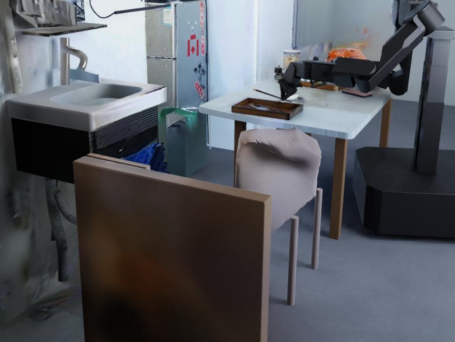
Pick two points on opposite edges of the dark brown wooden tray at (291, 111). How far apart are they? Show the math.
Physical size ≈ 30.1 cm
Edge pixels: (234, 104), (299, 112)
Apparent size = √((299 − 234)² + (112 − 104)²) = 65 px
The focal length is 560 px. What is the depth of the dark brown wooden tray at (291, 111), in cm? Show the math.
Distance from the camera = focal length × physical size ÷ apparent size = 560 × 30.1 ÷ 65 = 259.3 cm
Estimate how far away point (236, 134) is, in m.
2.64
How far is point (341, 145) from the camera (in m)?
2.42
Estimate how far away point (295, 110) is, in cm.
248.3
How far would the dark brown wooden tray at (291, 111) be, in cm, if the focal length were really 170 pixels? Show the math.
Distance from the camera = focal length × physical size ÷ apparent size = 170 × 30.1 ÷ 65 = 78.7 cm
